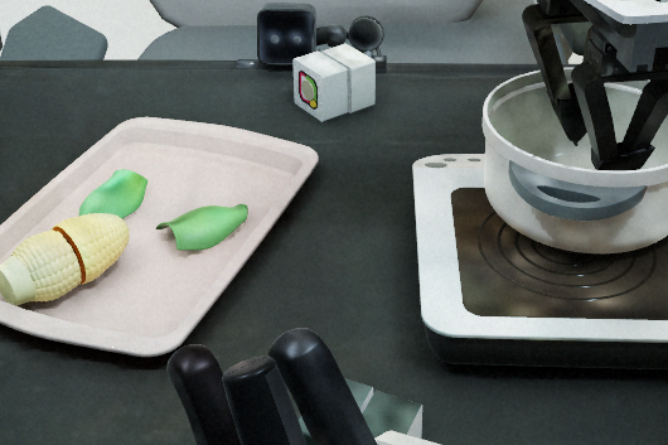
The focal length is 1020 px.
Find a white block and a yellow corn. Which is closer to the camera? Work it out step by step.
White block: pixel (361, 78), depth ≈ 72.0 cm
Yellow corn: pixel (38, 271), depth ≈ 53.6 cm
Comparison: 53.6 < 72.0
Closer: yellow corn
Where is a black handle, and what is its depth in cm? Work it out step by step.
Position in the image: (248, 404)
Opposite edges: (231, 417), (289, 397)
Span in the image = √((289 - 231)² + (417 - 397)²) = 61 px
Real span ≈ 1.6 cm
Distance = focal length · real span / span in the image = 1020 · 1.6 / 61 = 26.8 cm
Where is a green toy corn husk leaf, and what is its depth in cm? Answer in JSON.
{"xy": [187, 226], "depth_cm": 59.2}
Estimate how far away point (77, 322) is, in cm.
54.1
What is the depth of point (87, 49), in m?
1.244
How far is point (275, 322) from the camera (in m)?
0.539
